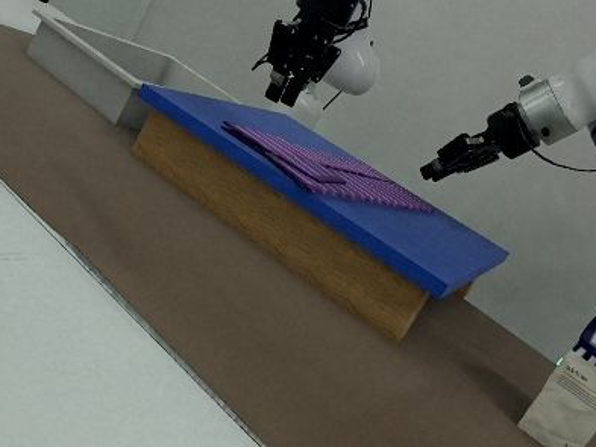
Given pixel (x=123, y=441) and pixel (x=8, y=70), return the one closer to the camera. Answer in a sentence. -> Pixel (x=123, y=441) is the nearer one.
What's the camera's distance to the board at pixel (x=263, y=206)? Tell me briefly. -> Looks like 0.992 metres.
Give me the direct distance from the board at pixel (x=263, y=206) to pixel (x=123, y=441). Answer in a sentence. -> They're about 0.525 metres apart.
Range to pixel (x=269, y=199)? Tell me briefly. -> 0.988 metres, roughly.
